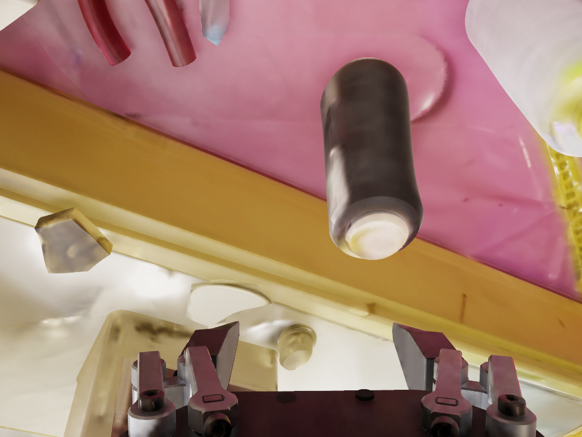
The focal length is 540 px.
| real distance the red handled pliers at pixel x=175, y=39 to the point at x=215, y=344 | 17 cm |
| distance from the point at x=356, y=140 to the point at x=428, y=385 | 13 cm |
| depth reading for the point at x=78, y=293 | 29 cm |
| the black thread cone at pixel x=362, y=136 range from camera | 26 cm |
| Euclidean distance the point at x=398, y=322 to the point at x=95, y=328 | 18 cm |
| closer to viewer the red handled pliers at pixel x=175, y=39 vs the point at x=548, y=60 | the point at x=548, y=60 |
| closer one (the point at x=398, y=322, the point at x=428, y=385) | the point at x=428, y=385 |
